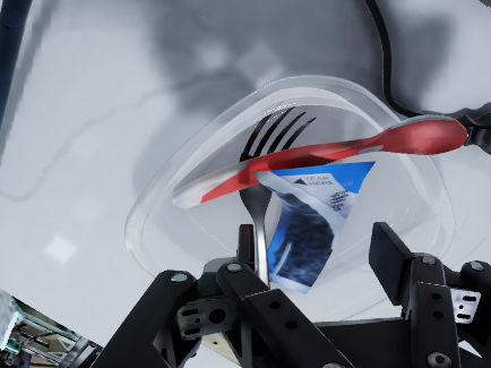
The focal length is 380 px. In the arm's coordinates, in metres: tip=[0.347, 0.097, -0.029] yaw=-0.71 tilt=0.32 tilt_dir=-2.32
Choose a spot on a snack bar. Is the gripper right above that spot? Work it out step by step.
Snack bar: at (306, 221)
Spot straight below the gripper: (306, 206)
Error right in the image ~ 0.003 m
Error up in the image ~ -0.021 m
Image right, in the arm's axes = (cos(yaw), sin(yaw)) = (cos(-0.71), sin(-0.71)) = (0.758, -0.652)
Image up, in the arm's axes = (-sin(yaw), cos(yaw)) = (0.652, 0.758)
Move = error right * image right + error up * image up = 0.003 * (0.758, -0.652) + (-0.021) * (0.652, 0.758) = (-0.011, -0.018) m
Goal = tip + move = (0.347, 0.097) + (-0.011, -0.018) = (0.336, 0.079) m
Distance to move = sqrt((-0.011)**2 + (-0.018)**2) = 0.021 m
Lined up (within 0.02 m)? 0.021 >= 0.02, so no
